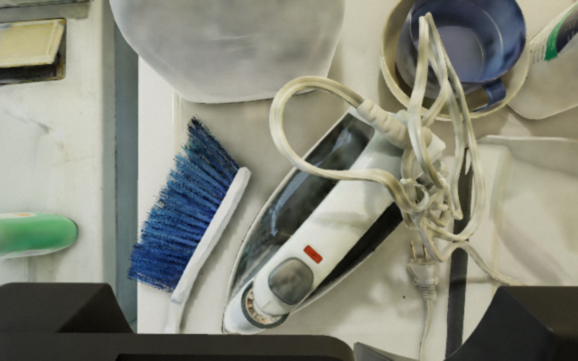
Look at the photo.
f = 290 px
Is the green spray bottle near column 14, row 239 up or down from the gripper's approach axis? down
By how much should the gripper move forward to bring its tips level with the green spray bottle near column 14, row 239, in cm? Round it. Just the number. 16
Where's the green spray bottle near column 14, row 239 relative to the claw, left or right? left
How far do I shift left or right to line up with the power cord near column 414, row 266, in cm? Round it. right: 12
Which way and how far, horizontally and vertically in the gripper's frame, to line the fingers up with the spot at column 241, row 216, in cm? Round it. left: 6, then down: 1
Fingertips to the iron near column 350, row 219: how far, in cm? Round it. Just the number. 8
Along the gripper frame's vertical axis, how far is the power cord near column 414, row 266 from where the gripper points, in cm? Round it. down: 5
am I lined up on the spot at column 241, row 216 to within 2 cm Nope
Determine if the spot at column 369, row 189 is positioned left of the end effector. Nope
